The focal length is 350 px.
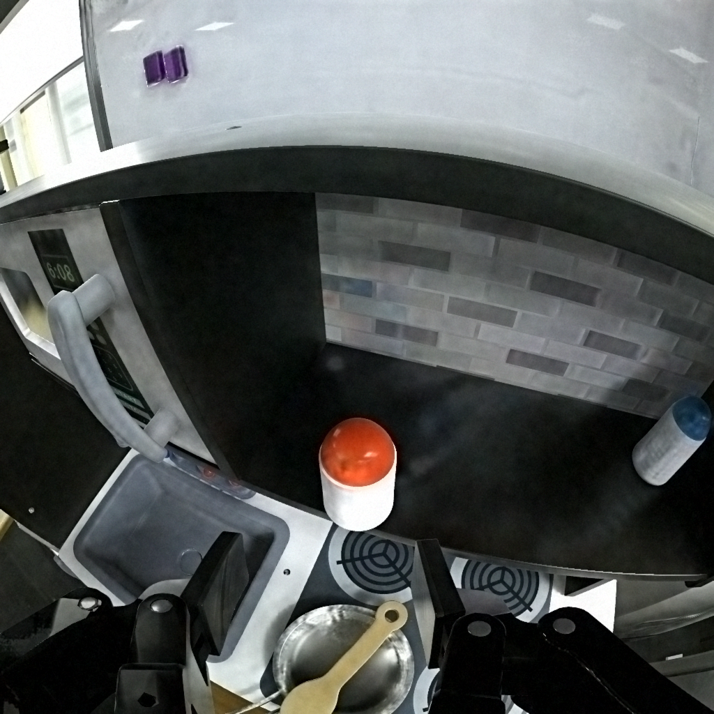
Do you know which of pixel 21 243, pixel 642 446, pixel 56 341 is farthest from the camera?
pixel 642 446

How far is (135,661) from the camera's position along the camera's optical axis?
0.037 meters

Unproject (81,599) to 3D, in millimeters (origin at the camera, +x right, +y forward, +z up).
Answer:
(-64, 49, -56)

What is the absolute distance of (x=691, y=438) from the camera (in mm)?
126

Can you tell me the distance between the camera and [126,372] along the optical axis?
0.150m

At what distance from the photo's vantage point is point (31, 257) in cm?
12.1

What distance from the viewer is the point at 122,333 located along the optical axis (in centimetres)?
12.5

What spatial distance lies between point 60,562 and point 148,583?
154 millimetres

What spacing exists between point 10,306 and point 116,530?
0.323 m

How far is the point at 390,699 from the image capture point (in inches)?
7.93

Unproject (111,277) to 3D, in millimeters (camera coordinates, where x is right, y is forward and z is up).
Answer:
(-88, 102, 29)

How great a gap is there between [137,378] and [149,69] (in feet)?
1.745

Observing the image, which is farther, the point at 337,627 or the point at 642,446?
the point at 337,627

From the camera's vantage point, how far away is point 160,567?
35.5cm

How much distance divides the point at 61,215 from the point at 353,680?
39.3 cm

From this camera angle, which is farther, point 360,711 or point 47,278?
point 360,711

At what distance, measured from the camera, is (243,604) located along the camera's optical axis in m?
0.280
